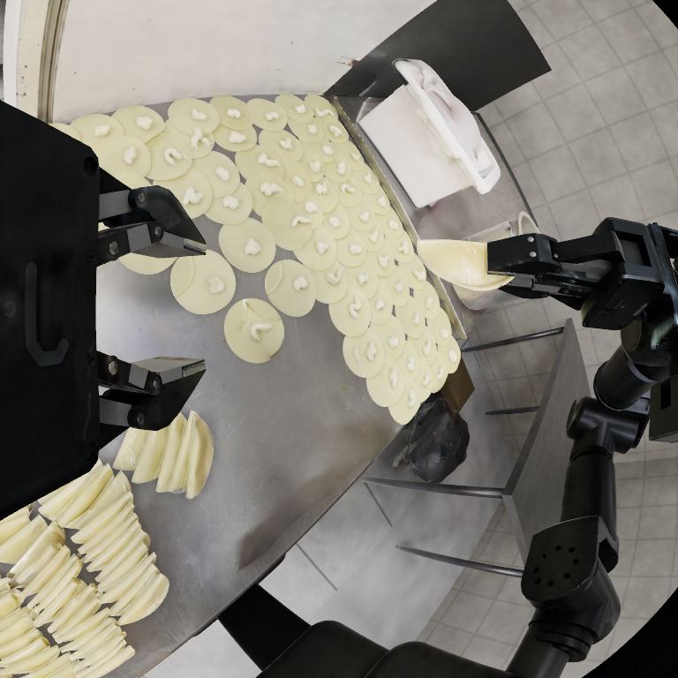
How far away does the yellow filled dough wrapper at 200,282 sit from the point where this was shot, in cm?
41.7cm
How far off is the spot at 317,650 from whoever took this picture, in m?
0.311m
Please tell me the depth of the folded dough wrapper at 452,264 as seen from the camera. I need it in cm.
25.1cm
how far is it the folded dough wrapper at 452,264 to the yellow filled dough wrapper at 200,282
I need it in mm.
310mm
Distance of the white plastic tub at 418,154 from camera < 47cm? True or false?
false
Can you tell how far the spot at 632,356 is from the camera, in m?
0.282m
